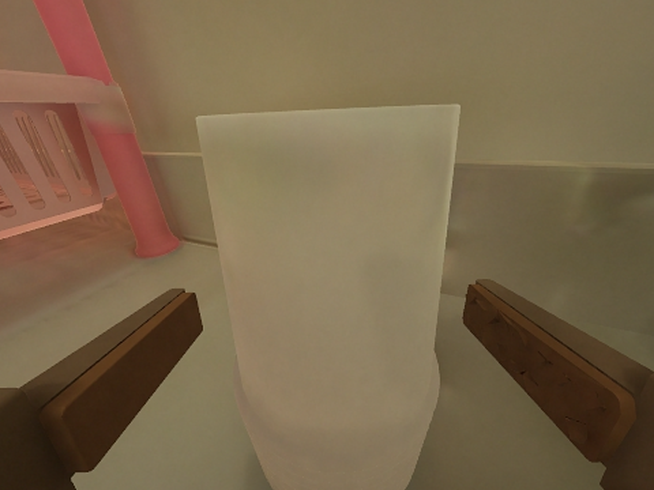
From where the camera stands, is the pink basket rack located at (67,22) or the spot at pixel (172,242) closer?
A) the pink basket rack located at (67,22) B) the spot at pixel (172,242)
A)
From where the camera stands, is the spot at pixel (429,271) or the spot at pixel (17,189) closer?
A) the spot at pixel (17,189) B) the spot at pixel (429,271)
B)
From where the camera stands, is the spot at pixel (59,30) or the spot at pixel (6,87) closer?
A) the spot at pixel (6,87) B) the spot at pixel (59,30)
A)
What distance separates the spot at pixel (338,489) from the camera?
A) 3cm B) 6cm C) 12cm D) 24cm
B)
dist the spot at pixel (429,271) to the pink basket rack located at (67,22)?
A) 27cm B) 55cm
A)
